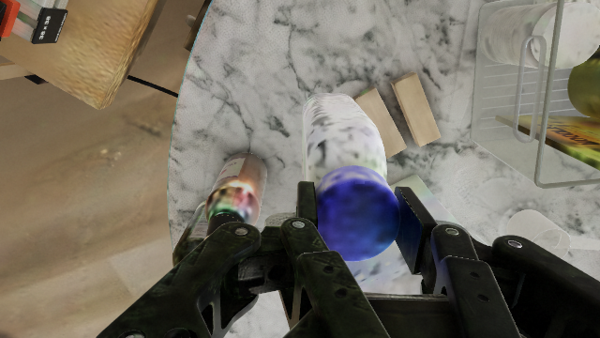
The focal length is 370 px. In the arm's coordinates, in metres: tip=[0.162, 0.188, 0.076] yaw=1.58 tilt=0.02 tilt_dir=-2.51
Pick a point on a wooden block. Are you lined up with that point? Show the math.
Wooden block: at (416, 113)
Spot straight below the gripper: (329, 133)
Offset right in the picture ≈ 0.100 m
Offset up in the picture ≈ 0.000 m
Picture right, in the arm's axes = (cos(yaw), sin(yaw)) = (cos(1.58), sin(1.58)) = (-0.009, 1.000)
Picture up, in the arm's axes = (-sin(yaw), cos(yaw)) = (-1.000, -0.009)
Move = offset right × picture right + offset up × picture up = 0.100 × (-0.009, 1.000) + 0.000 × (-1.000, -0.009) = (-0.001, 0.100) m
Target = tip + move = (0.162, 0.188) + (-0.001, 0.100) = (0.161, 0.288) m
Distance to move = √((-0.001)² + 0.100²) = 0.100 m
Lined up (within 0.02 m)? 0.100 ≥ 0.02, so no
